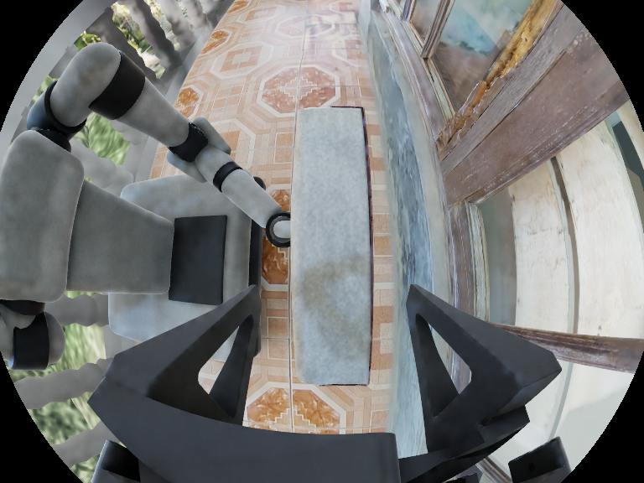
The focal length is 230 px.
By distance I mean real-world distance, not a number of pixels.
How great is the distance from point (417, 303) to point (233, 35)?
1.575m

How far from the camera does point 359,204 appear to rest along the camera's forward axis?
131mm

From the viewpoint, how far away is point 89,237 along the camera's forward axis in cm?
22.5

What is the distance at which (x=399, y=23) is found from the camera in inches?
18.00

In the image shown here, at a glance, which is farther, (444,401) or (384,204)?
(384,204)

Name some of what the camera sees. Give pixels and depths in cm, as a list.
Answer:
- grey block (322, 326): 12.7 cm

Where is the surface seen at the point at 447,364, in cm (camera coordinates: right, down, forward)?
(24.0, 23.5, 36.1)

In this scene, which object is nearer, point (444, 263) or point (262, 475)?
point (262, 475)

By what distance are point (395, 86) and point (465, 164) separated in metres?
0.375

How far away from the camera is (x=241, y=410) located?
0.258ft

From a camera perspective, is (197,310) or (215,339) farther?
(197,310)

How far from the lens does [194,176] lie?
16.31 inches

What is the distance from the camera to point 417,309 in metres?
0.096

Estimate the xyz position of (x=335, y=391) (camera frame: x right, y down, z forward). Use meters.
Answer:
(0.040, 0.431, 0.579)

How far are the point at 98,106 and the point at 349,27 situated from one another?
1296mm

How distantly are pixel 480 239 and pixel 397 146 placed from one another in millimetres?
378

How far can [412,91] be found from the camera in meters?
0.493

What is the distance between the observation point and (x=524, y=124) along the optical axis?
0.175 metres
